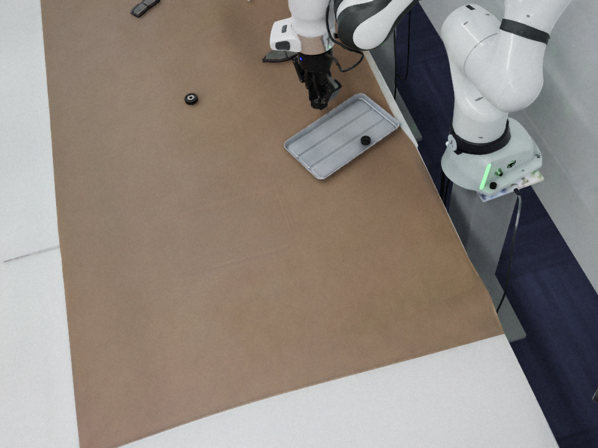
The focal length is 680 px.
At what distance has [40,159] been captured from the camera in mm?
1618

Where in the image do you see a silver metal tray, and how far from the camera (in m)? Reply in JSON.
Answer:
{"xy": [359, 115], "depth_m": 1.594}

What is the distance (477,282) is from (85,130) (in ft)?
3.23

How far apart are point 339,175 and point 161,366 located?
0.56m

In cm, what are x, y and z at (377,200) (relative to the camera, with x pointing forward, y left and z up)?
(145.9, -16.6, 5.0)

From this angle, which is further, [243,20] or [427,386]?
[243,20]

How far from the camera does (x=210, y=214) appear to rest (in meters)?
1.48

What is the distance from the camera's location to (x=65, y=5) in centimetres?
193.7

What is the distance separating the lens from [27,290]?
4.657ft

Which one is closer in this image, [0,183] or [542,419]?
[542,419]

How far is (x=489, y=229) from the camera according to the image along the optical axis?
1759mm

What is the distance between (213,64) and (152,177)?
14.83 inches

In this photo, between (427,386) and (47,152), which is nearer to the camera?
(427,386)

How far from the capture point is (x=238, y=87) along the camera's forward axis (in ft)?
5.54

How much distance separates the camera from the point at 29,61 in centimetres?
181.8

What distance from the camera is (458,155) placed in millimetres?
1522

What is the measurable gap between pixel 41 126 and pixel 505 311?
1.42m

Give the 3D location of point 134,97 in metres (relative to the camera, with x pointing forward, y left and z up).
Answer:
(1.704, 0.412, 0.319)
